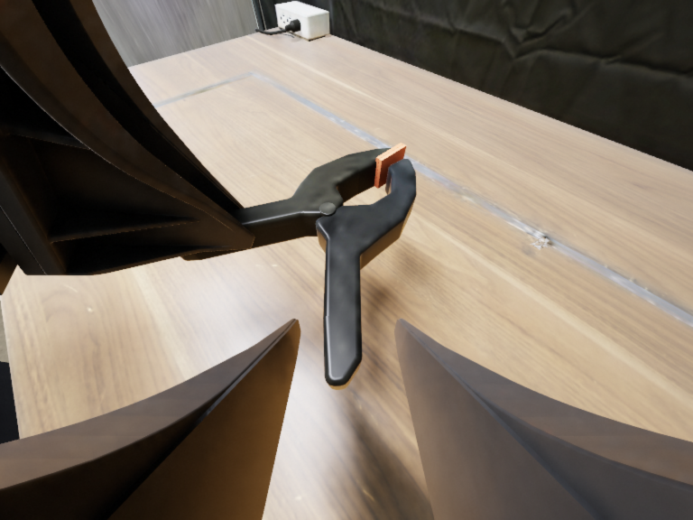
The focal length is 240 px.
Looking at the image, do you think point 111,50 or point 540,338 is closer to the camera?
point 111,50

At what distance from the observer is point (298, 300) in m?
0.24

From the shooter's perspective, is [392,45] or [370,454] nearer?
[370,454]

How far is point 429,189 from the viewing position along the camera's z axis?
1.050ft

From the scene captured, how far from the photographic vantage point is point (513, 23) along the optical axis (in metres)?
0.38

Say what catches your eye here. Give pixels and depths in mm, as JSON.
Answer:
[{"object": "white power outlet box", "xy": [296, 15], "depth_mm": 596}, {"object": "big clip", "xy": [354, 245], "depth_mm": 130}]

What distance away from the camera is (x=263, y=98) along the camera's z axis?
1.499ft

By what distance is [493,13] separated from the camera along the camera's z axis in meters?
0.39

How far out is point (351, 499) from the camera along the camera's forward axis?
0.527 ft

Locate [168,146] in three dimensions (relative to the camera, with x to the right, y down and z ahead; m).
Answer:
(-0.079, -0.050, 0.107)

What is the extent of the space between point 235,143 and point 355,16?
46.3 cm

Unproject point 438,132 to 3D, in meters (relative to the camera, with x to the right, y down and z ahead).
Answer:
(0.150, -0.207, 0.391)

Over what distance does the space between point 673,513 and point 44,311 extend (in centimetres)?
38.5

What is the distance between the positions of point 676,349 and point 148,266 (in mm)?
505

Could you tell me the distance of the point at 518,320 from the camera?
22.5cm

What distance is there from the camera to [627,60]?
12.95 inches

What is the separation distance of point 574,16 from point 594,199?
26.5cm

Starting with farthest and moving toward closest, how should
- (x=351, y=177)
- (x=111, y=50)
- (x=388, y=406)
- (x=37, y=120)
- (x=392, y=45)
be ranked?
(x=392, y=45), (x=388, y=406), (x=351, y=177), (x=111, y=50), (x=37, y=120)
